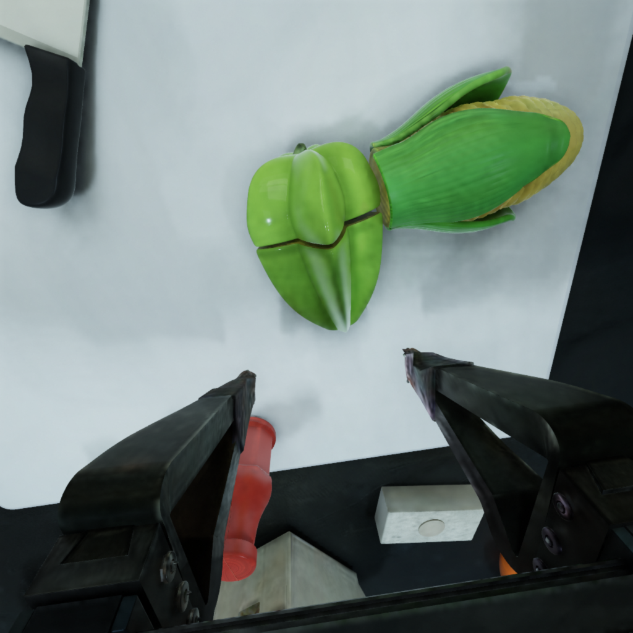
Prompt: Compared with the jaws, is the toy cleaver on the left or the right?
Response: Left

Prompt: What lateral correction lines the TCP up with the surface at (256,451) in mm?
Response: Left by 37 mm

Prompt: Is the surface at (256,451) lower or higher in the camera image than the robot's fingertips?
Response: Lower

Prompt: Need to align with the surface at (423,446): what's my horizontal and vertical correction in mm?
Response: Right by 68 mm, down by 91 mm

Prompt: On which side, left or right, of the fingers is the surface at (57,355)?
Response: Left

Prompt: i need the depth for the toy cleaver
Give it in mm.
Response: 113 mm

